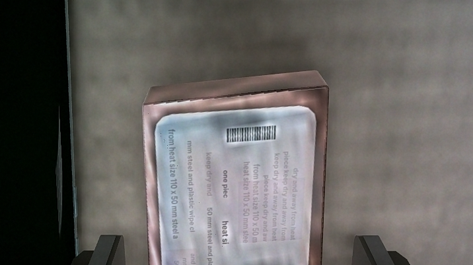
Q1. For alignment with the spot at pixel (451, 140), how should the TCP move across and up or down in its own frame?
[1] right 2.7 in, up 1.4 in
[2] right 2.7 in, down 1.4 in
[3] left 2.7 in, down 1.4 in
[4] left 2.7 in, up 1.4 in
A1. 1

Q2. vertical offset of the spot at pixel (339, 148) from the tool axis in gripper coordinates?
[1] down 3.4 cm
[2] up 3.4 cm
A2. 2

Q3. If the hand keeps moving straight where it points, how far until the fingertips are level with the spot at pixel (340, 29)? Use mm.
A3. 11 mm

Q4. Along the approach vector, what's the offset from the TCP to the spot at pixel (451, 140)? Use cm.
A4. 1.2 cm

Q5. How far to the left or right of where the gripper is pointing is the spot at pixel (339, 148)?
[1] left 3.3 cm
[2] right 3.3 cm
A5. 2

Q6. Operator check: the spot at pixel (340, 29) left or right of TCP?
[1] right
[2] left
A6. 1

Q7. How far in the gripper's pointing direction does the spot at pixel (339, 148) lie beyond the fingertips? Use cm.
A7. 1.2 cm

